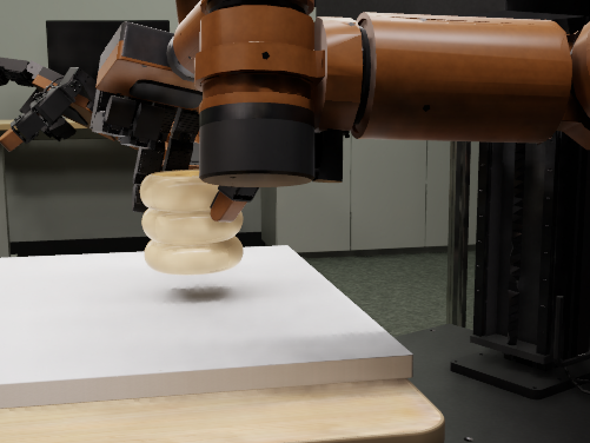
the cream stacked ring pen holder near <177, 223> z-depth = 31.3 in
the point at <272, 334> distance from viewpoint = 28.3 in
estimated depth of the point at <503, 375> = 49.9 in
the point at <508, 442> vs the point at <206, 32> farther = the point at <508, 442>
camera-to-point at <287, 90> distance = 20.8 in
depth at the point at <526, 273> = 50.6 in
